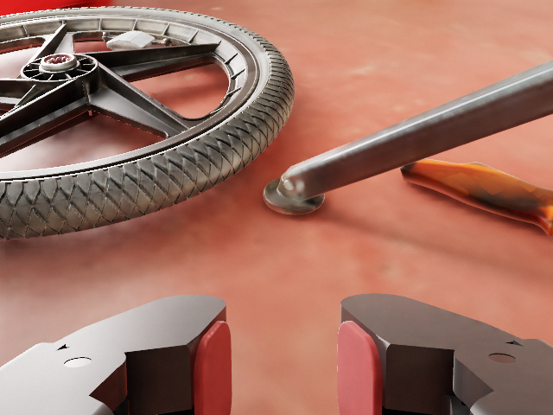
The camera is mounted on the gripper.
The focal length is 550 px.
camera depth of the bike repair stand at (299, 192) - 18 inches
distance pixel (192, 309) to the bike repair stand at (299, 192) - 12 inches
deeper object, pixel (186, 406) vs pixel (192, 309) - pixel (192, 309)
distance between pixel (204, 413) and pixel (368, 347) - 2 inches
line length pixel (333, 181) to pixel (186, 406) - 12 inches
